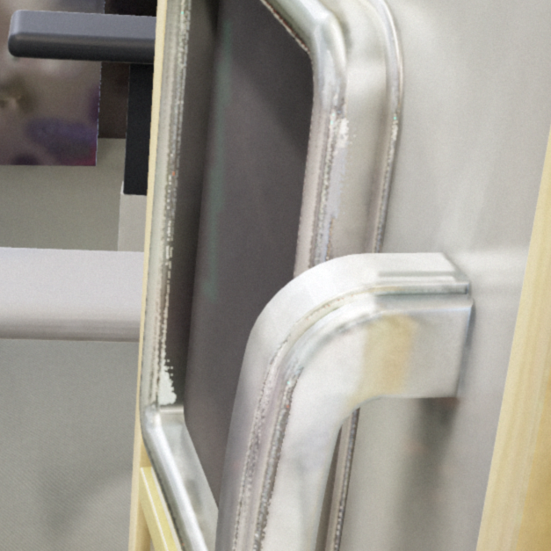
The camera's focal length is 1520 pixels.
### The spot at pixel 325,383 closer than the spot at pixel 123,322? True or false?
True.

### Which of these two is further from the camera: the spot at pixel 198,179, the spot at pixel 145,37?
The spot at pixel 145,37, it's more distant.

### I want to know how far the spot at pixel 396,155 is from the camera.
Around 27.9 cm.

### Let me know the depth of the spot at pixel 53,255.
The depth is 86.8 cm.

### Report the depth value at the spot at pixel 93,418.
It's about 112.4 cm away.

